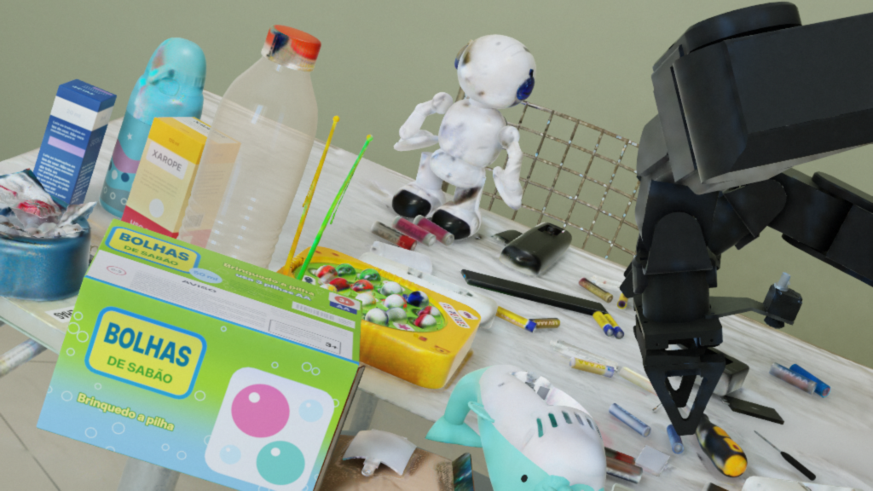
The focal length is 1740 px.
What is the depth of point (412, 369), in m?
1.43
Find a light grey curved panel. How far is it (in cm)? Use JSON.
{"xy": [396, 447], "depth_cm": 125.1}
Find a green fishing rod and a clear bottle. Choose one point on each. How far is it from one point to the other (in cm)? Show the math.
Green fishing rod: pixel (321, 232), depth ~ 143.4 cm
Clear bottle: pixel (251, 199), depth ~ 138.5 cm
Difference in the image plane ~ 5.9 cm
Depth difference = 143.4 - 138.5 = 4.9 cm
Distance = sqrt(difference in the image plane**2 + depth difference**2) = sqrt(5.9**2 + 4.9**2) = 7.7 cm
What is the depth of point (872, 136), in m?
1.17
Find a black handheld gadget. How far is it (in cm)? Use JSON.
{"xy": [530, 248], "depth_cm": 186.4}
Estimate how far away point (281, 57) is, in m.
1.37
